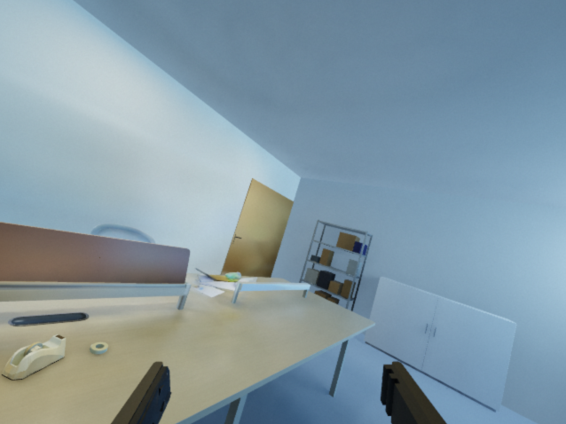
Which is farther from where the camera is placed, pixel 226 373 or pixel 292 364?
pixel 292 364

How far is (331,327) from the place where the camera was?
1.664 metres

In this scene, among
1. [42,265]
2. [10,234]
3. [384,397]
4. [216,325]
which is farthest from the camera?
[216,325]

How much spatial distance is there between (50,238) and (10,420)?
0.495m

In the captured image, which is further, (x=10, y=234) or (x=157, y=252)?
(x=157, y=252)

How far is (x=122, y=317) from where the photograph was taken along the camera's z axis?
3.052 feet

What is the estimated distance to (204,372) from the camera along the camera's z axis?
779mm

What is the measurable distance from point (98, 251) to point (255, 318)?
90.9 cm

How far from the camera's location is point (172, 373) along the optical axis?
2.366 feet

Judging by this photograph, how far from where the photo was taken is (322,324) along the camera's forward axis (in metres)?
1.677

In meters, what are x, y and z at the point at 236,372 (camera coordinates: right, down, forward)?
(-0.180, 0.593, 0.837)

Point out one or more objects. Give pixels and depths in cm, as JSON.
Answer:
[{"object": "dark cable grommet", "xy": [78, 317], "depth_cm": 83.2}, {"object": "white tape dispenser", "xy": [55, 349], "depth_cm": 60.6}]

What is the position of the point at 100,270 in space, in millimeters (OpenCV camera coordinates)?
(-726, 234, 860)

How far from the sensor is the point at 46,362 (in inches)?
23.06

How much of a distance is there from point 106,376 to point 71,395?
0.090 meters

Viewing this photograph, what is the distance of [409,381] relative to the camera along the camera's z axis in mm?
83

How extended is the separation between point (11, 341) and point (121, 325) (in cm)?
29.8

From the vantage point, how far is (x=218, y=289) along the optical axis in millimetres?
1670
